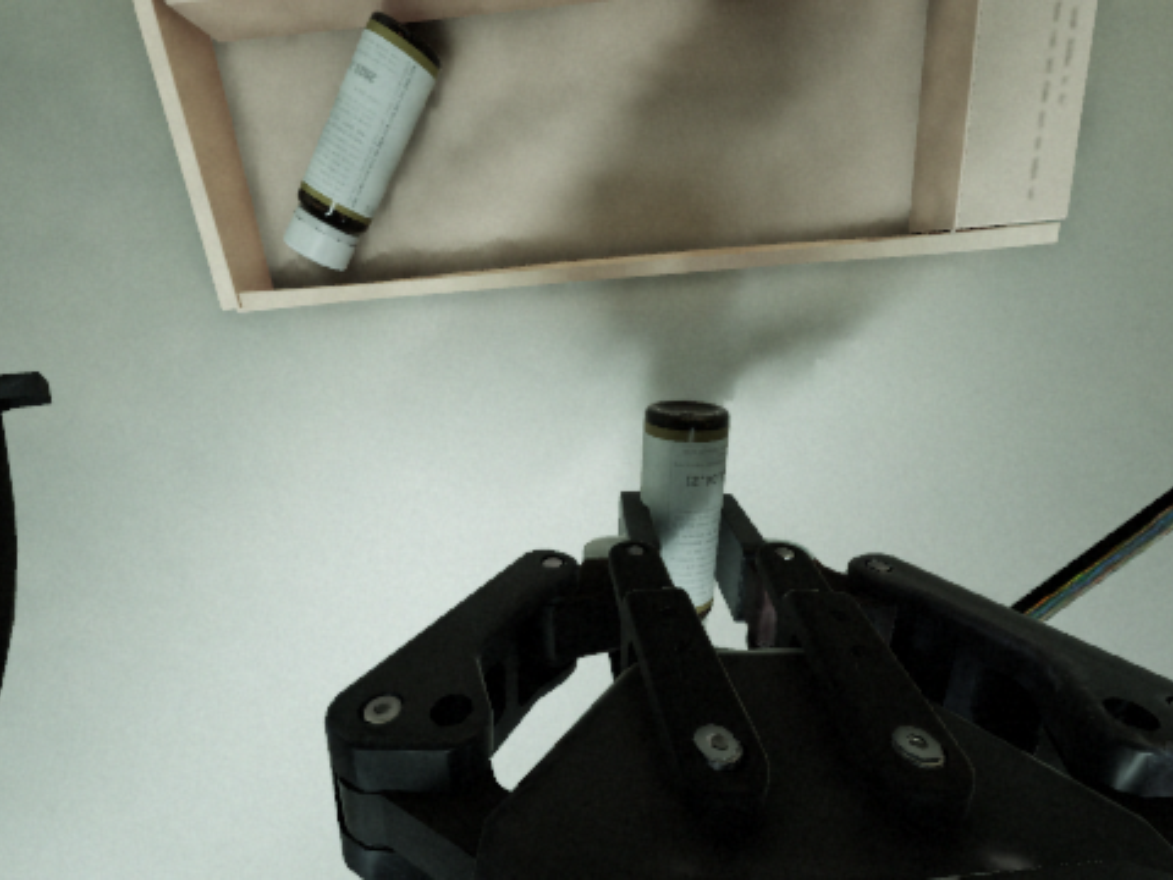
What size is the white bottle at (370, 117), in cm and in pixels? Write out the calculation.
Real span ≈ 6.7 cm
Endpoints: (319, 232), (410, 31)
Span in pixels = sqrt((410 - 319)^2 + (232 - 31)^2) = 221 px
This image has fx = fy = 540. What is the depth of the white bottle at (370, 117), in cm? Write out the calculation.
Distance from the camera = focal length * real span / span in pixels = 540 * 6.7 / 221 = 16.4 cm
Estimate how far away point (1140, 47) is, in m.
0.188
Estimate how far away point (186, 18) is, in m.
0.169
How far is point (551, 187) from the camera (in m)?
0.199
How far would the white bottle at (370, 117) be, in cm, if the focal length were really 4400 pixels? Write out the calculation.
Distance from the camera = focal length * real span / span in pixels = 4400 * 6.7 / 221 = 133.4 cm
